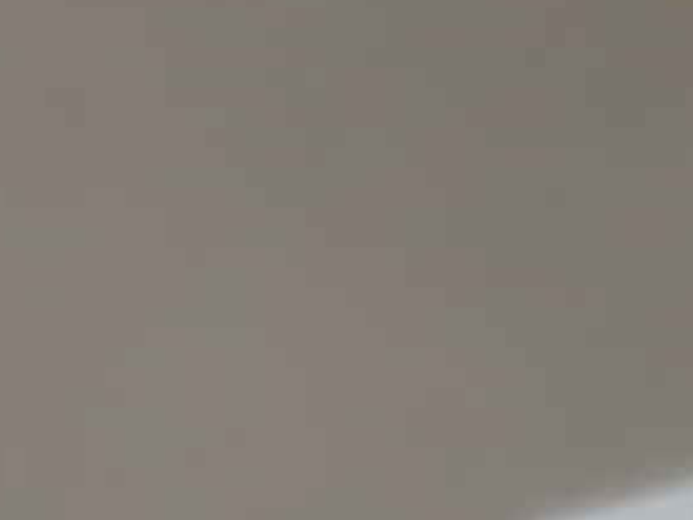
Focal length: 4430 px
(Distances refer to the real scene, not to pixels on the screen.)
the point at (611, 343) / the point at (404, 76) distance = 3 centimeters
the point at (654, 293) to the point at (296, 36) dist = 4 centimeters
spatial distance the point at (399, 413) to the point at (118, 226) = 3 centimeters
the point at (404, 76) distance from lens = 36 centimeters
camera-to-point at (654, 293) distance = 35 centimeters
the point at (399, 413) z-depth = 34 centimeters
